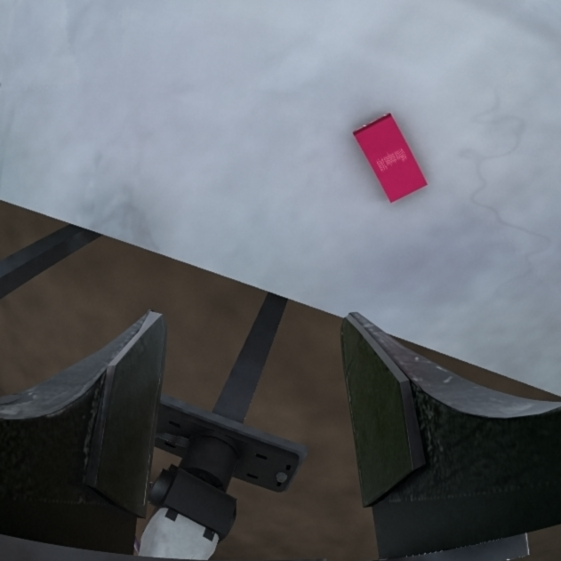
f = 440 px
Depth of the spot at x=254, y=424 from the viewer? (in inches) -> 50.1 in from the camera.
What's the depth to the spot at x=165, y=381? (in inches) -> Somewhere near 49.8 in.
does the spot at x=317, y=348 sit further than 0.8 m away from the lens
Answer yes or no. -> Yes.
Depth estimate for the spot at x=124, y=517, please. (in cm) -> Close to 9.9 cm.
